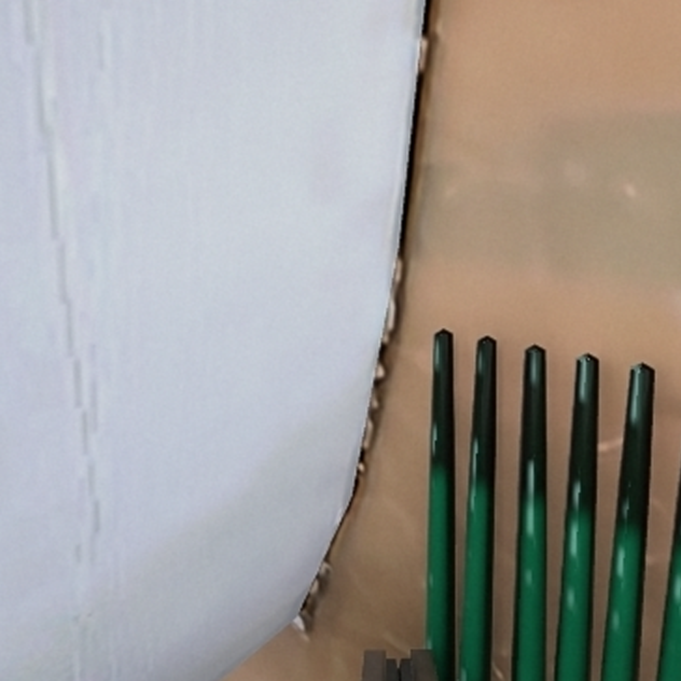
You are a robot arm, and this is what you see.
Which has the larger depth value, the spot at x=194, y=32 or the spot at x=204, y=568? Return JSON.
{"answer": "spot at x=204, y=568"}
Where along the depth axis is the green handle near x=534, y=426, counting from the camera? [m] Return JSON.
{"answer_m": 0.109}
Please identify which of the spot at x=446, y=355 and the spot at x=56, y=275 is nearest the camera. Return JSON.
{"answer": "spot at x=56, y=275"}
